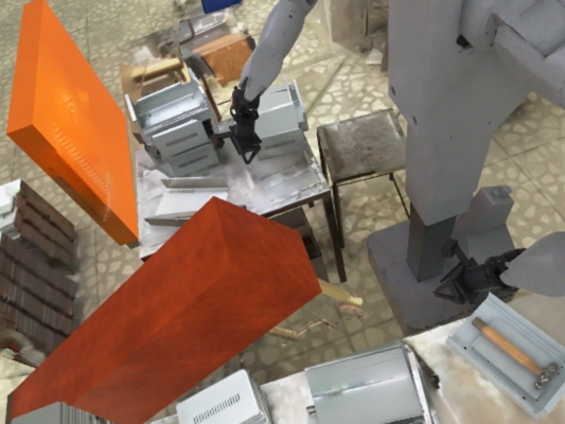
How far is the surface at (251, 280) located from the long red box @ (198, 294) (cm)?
15 cm

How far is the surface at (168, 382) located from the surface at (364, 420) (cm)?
82 cm

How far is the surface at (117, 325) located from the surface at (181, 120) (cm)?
75 cm

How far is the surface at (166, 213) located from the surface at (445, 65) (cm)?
112 cm

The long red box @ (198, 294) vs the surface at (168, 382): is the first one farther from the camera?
no

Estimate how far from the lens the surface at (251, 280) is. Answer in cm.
123 cm

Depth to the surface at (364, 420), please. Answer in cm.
109 cm

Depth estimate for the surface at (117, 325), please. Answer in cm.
144 cm

